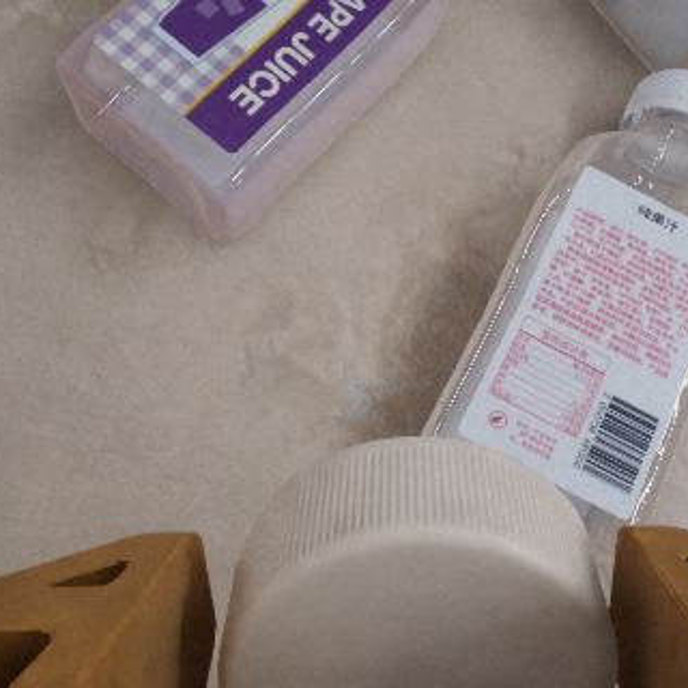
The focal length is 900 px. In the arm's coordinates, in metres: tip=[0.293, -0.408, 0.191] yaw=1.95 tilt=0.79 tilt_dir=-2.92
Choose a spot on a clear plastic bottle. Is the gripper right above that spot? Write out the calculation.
Clear plastic bottle: pixel (592, 325)
Where the gripper would land: (328, 576)
Gap right in the image ≈ 0.070 m
Gap up in the image ≈ 0.069 m
Image right, in the arm's axes = (cos(yaw), sin(yaw)) = (cos(1.95), sin(1.95)) = (-0.370, 0.929)
Image up, in the arm's axes = (-sin(yaw), cos(yaw)) = (-0.929, -0.370)
Move = gap right · image right + gap up · image up = 0.070 · (-0.370, 0.929) + 0.069 · (-0.929, -0.370) = (-0.090, 0.040) m
Target = tip + move = (0.293, -0.408) + (-0.090, 0.040) = (0.203, -0.368) m
Distance to move = √((-0.090)² + 0.040²) = 0.098 m
Lined up (within 0.02 m)? 0.098 ≥ 0.02, so no
